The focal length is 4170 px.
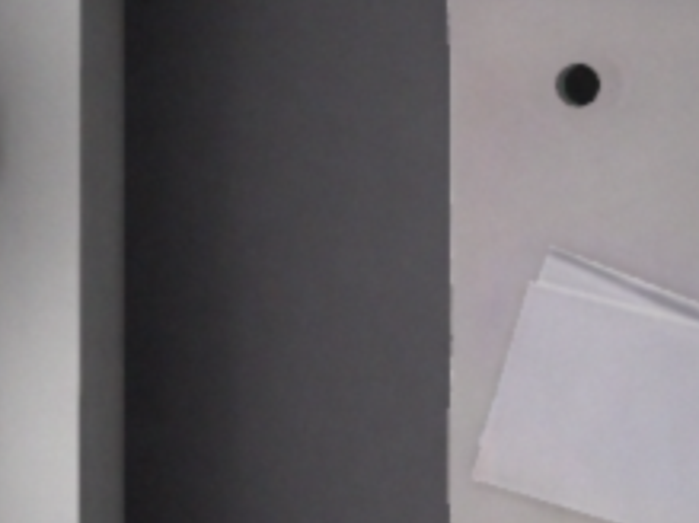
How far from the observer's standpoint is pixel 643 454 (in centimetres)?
440.6

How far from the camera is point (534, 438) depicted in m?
4.419

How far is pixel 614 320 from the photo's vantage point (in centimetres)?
443.7

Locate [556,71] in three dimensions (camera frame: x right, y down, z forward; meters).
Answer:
(0.224, -0.205, 4.502)

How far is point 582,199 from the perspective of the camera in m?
4.471

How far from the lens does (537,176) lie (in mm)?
4480

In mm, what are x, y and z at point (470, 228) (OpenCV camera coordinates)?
(130, -36, 4475)

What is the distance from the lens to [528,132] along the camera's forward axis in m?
4.491

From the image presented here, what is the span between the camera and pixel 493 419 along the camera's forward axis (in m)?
4.427

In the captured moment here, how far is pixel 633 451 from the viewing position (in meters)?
4.407

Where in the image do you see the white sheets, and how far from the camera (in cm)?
[675, 412], 441.2 cm
